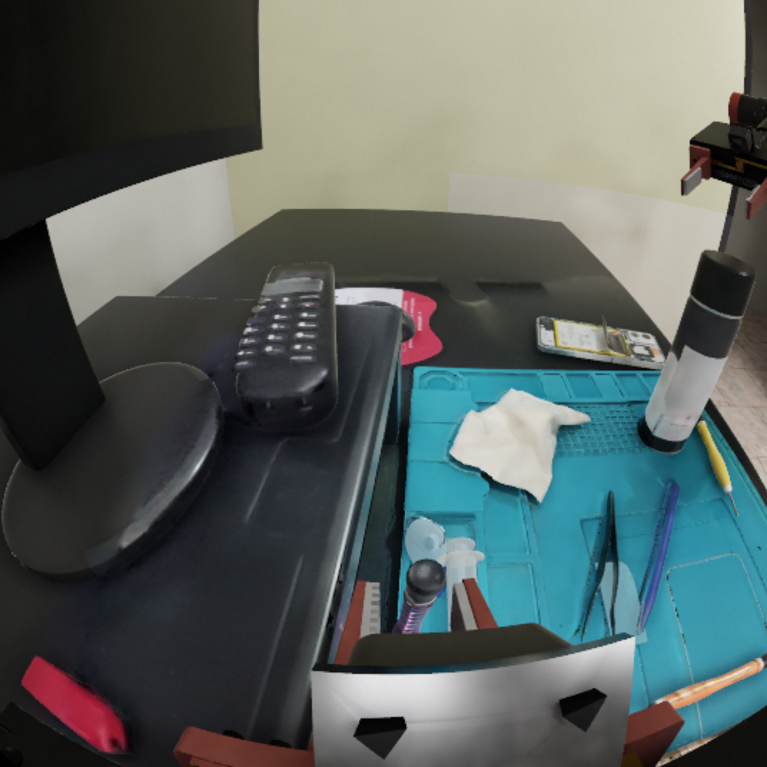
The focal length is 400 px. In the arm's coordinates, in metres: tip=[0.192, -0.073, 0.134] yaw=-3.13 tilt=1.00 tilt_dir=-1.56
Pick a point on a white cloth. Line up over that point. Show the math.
White cloth: pixel (497, 437)
Spot straight below the gripper: (408, 651)
Error right in the picture ≈ 0.069 m
Error up in the picture ≈ 0.154 m
Picture right, in the arm's axes = (cos(yaw), sin(yaw)) = (cos(-3.13), sin(-3.13)) = (-1.000, -0.012)
Picture up, in the arm's axes = (-sin(yaw), cos(yaw)) = (0.012, -1.000)
Move = error right · picture right + error up · picture up = 0.069 · (-1.000, -0.012) + 0.154 · (0.012, -1.000) = (-0.067, -0.155) m
Goal = tip + move = (0.192, -0.073) + (-0.067, -0.155) = (0.125, -0.228) m
Distance to move = √((-0.067)² + (-0.155)²) = 0.169 m
Already lined up (within 0.02 m)? 0.169 ≥ 0.02, so no
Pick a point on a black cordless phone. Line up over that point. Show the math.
Black cordless phone: pixel (266, 365)
Spot straight below the gripper: (408, 651)
Error right in the picture ≈ -0.066 m
Error up in the picture ≈ 0.099 m
Picture right, in the arm's axes = (cos(yaw), sin(yaw)) = (cos(-3.13), sin(-3.13)) = (-1.000, -0.012)
Picture up, in the arm's axes = (-sin(yaw), cos(yaw)) = (0.012, -1.000)
Move = error right · picture right + error up · picture up = -0.066 · (-1.000, -0.012) + 0.099 · (0.012, -1.000) = (0.067, -0.098) m
Goal = tip + move = (0.192, -0.073) + (0.067, -0.098) = (0.259, -0.171) m
Distance to move = √(0.067² + (-0.098)²) = 0.119 m
Already lined up (within 0.02 m)? 0.119 ≥ 0.02, so no
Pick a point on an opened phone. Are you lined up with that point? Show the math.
Opened phone: pixel (560, 334)
Spot straight below the gripper: (408, 651)
Error right in the picture ≈ 0.191 m
Error up in the picture ≈ 0.336 m
Picture right, in the arm's axes = (cos(yaw), sin(yaw)) = (cos(-3.13), sin(-3.13)) = (-1.000, -0.012)
Picture up, in the arm's axes = (-sin(yaw), cos(yaw)) = (0.012, -1.000)
Move = error right · picture right + error up · picture up = 0.191 · (-1.000, -0.012) + 0.336 · (0.012, -1.000) = (-0.187, -0.338) m
Goal = tip + move = (0.192, -0.073) + (-0.187, -0.338) = (0.005, -0.411) m
Distance to move = √((-0.187)² + (-0.338)²) = 0.386 m
Lined up (within 0.02 m)? 0.386 ≥ 0.02, so no
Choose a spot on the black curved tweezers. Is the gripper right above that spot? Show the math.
Black curved tweezers: pixel (608, 537)
Spot straight below the gripper: (408, 651)
Error right in the picture ≈ 0.133 m
Error up in the picture ≈ 0.066 m
Picture right, in the arm's axes = (cos(yaw), sin(yaw)) = (cos(-3.13), sin(-3.13)) = (-1.000, -0.012)
Picture up, in the arm's axes = (-sin(yaw), cos(yaw)) = (0.012, -1.000)
Move = error right · picture right + error up · picture up = 0.133 · (-1.000, -0.012) + 0.066 · (0.012, -1.000) = (-0.132, -0.068) m
Goal = tip + move = (0.192, -0.073) + (-0.132, -0.068) = (0.060, -0.141) m
Distance to move = √((-0.132)² + (-0.068)²) = 0.148 m
Lined up (within 0.02 m)? 0.148 ≥ 0.02, so no
